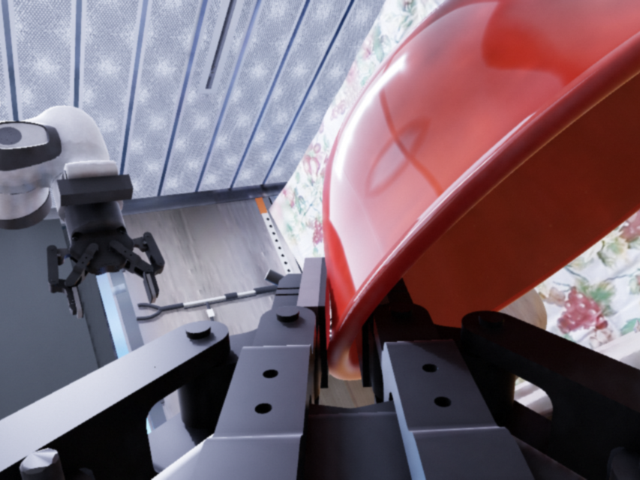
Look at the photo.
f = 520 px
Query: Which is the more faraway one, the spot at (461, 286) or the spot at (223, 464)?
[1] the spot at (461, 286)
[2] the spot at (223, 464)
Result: 1
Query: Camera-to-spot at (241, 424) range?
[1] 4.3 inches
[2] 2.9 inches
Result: 2
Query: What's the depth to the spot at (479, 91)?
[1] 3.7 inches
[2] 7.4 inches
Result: 1
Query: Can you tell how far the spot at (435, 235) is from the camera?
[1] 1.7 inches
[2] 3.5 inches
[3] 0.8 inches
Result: 2
